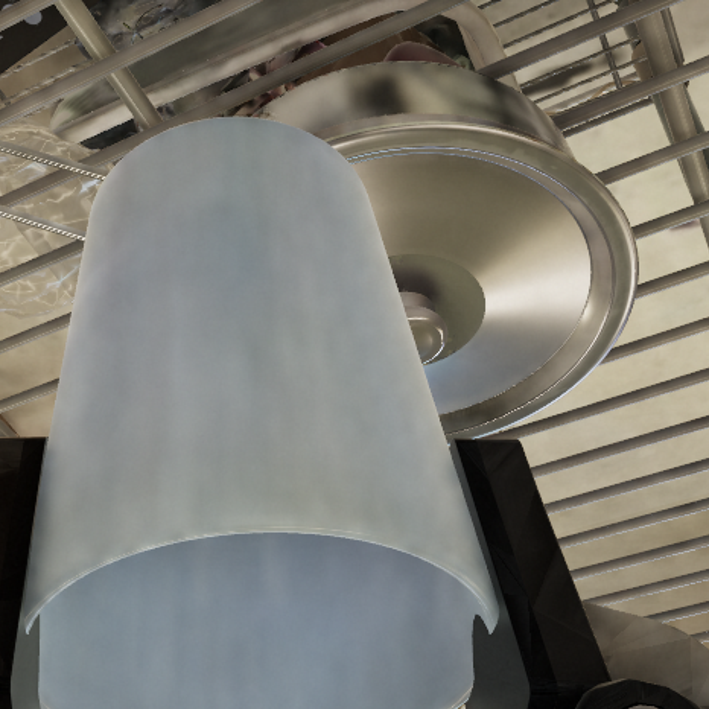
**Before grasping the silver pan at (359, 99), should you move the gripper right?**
yep

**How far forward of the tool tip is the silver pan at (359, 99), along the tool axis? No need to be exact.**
5 in

